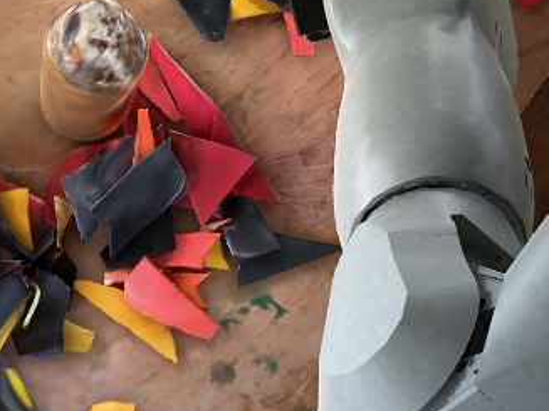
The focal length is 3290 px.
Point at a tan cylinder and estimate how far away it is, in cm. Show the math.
Location: (103, 71)
Edges: (42, 50), (136, 85)
Span in pixels = √((136 - 42)² + (85 - 50)²) = 100 px
Real span ≈ 6.6 cm
Distance = focal length × real span / span in pixels = 3290 × 6.6 / 100 = 217.1 cm
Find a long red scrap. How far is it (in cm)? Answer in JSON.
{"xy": [192, 98], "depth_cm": 225.2}
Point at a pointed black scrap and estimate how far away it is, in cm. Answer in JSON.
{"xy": [298, 255], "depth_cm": 220.3}
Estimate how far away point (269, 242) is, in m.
2.199
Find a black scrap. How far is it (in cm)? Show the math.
Location: (140, 249)
Edges: (108, 268), (174, 226)
Span in pixels = √((174 - 108)² + (268 - 226)²) = 78 px
Real span ≈ 5.4 cm
Distance = focal length × real span / span in pixels = 3290 × 5.4 / 78 = 227.8 cm
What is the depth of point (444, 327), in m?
1.571
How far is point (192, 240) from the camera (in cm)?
219.8
